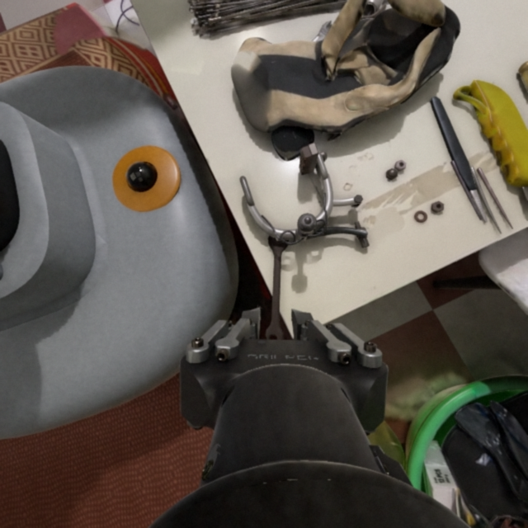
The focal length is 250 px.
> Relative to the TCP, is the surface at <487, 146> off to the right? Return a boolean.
true
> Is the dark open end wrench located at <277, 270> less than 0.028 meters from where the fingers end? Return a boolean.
false
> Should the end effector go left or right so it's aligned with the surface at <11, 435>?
left
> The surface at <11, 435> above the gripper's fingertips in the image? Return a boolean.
false
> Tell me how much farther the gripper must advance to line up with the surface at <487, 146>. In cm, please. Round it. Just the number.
6
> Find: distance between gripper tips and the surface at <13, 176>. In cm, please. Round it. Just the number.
31
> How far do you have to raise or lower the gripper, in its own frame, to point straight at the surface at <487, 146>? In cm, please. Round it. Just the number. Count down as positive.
-16
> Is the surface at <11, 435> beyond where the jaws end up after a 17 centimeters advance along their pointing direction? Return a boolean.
false
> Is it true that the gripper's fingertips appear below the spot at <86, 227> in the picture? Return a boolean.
true
